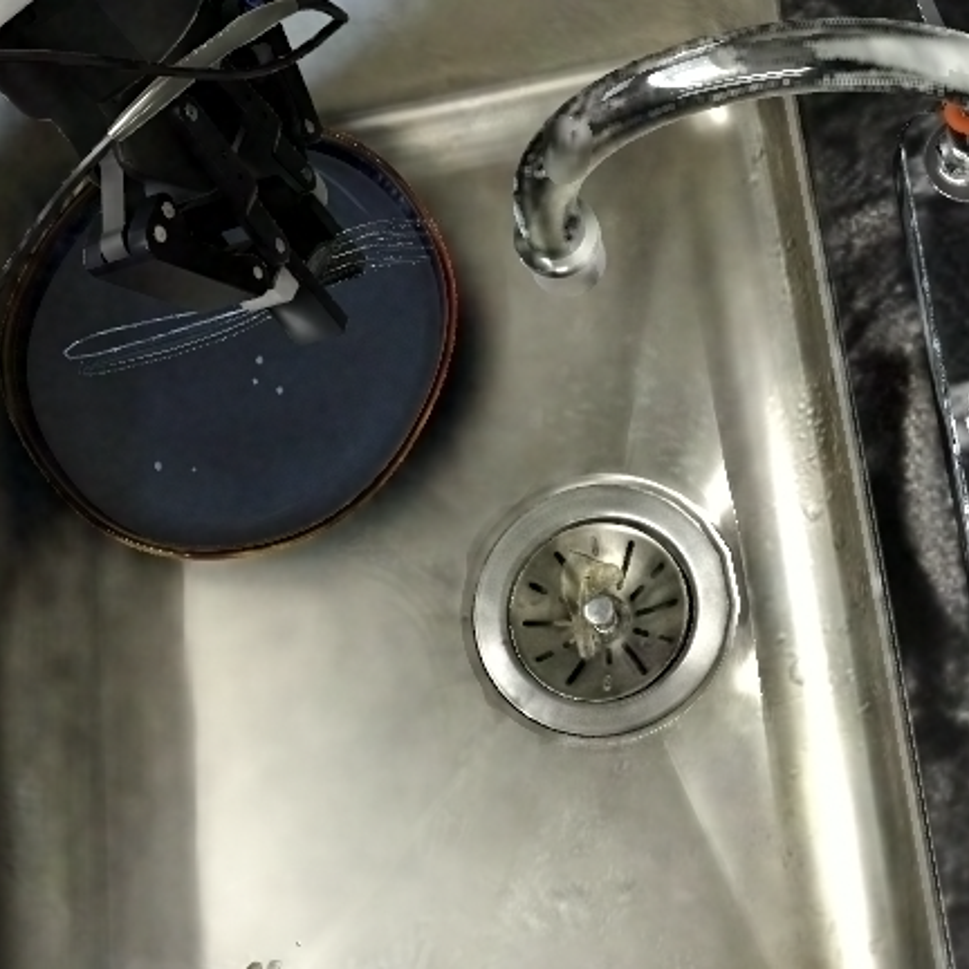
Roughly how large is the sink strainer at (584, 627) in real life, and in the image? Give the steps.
True span ~ 8.3 cm
Edges: (535, 677), (664, 547)
Span in the image = sqrt((664 - 535)**2 + (677 - 547)**2) = 183 px
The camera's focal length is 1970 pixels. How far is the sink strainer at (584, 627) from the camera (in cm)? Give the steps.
Distance = focal length * true span / span in the image = 1970 * 8.3 / 183 = 89.3 cm
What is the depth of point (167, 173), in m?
0.63
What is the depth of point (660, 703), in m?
0.87
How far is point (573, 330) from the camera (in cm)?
92.6
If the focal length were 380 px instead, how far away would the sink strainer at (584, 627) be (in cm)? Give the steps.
Distance = focal length * true span / span in the image = 380 * 8.3 / 183 = 17.2 cm
